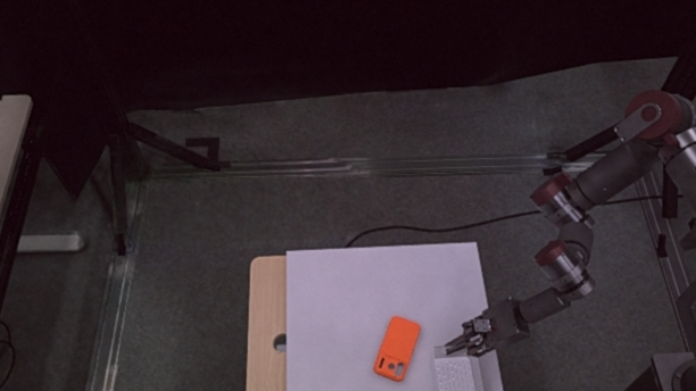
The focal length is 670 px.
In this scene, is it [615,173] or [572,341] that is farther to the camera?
[572,341]

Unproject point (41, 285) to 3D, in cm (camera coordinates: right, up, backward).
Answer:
(-113.9, -33.6, -243.3)

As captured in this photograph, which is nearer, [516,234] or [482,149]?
[516,234]

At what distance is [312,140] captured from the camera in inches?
110.29

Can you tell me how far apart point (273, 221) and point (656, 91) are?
160.0cm

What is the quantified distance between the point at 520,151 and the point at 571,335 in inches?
31.36

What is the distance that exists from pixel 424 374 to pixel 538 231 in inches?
45.18

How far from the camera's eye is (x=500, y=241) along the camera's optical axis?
2521 mm

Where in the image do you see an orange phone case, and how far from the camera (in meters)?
(402, 333), 1.615 meters

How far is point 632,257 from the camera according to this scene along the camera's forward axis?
2479mm

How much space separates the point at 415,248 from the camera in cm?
176.0

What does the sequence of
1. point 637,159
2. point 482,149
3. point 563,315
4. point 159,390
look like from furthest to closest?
point 482,149, point 563,315, point 159,390, point 637,159

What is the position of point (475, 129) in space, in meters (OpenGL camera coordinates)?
(0.536, 0.279, -2.824)

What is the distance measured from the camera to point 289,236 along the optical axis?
254.0 cm

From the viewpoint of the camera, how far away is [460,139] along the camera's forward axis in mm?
2795

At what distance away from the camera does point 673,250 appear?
8.102 feet

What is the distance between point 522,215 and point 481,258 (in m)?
0.252

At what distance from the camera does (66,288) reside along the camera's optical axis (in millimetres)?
2427
